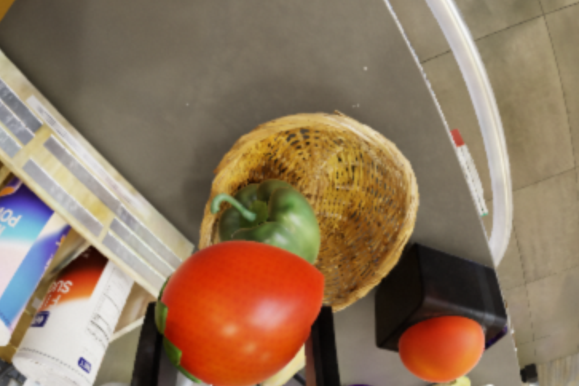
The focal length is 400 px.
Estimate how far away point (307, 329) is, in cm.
10.7
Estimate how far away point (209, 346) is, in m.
0.097
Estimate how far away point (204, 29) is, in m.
0.262
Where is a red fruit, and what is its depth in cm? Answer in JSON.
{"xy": [217, 315], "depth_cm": 9.6}
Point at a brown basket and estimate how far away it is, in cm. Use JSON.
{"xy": [324, 163], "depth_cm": 32.4}
